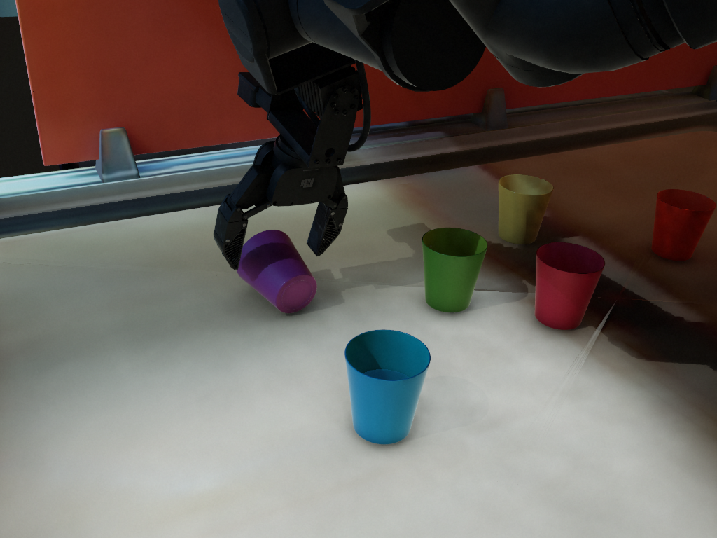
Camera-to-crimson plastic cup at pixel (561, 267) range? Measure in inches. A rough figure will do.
The range from the camera to the crimson plastic cup at pixel (561, 267) is 33 in.

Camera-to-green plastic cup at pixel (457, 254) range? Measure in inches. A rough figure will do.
The range from the camera to the green plastic cup at pixel (457, 254) is 34 in.

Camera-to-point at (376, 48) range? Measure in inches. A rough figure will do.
The range from the camera to the point at (376, 48) is 19 in.

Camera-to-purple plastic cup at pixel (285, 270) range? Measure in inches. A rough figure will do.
The range from the camera to the purple plastic cup at pixel (285, 270) is 32 in.

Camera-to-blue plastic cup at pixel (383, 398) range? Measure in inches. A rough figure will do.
The range from the camera to the blue plastic cup at pixel (383, 398) is 24 in.

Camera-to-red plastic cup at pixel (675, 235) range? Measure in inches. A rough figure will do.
The range from the camera to the red plastic cup at pixel (675, 235) is 38 in.

